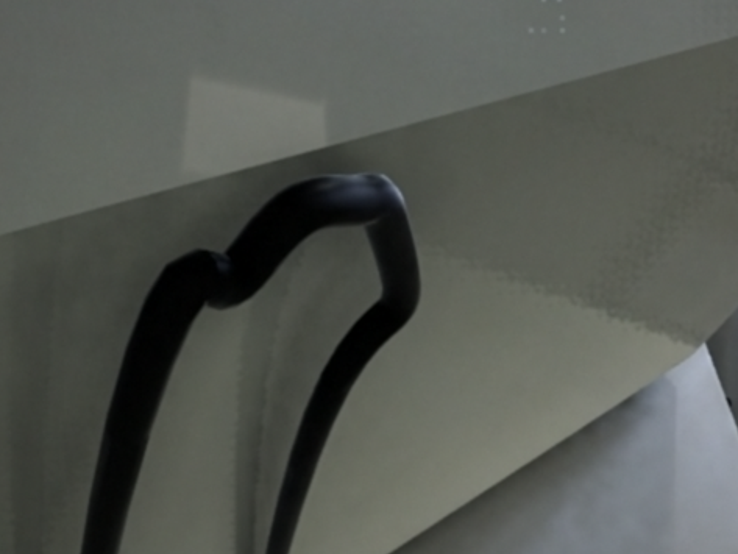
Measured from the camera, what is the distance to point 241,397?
0.188m

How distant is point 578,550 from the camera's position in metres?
0.504

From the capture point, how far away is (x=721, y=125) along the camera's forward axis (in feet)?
0.913

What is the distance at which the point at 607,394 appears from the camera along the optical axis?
516mm

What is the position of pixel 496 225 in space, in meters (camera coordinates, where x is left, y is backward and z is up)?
(-0.030, -0.216, 0.011)

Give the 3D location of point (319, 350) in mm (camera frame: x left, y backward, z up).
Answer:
(11, -198, -17)

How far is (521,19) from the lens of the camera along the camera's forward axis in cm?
19.9

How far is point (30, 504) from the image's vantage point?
160 mm

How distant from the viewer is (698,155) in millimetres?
285

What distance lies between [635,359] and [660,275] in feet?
0.414

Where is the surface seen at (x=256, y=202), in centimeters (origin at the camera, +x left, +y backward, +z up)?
(1.8, -14.1, 1.1)

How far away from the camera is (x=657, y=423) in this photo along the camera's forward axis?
60.2cm

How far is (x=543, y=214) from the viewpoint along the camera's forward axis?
23.2 cm
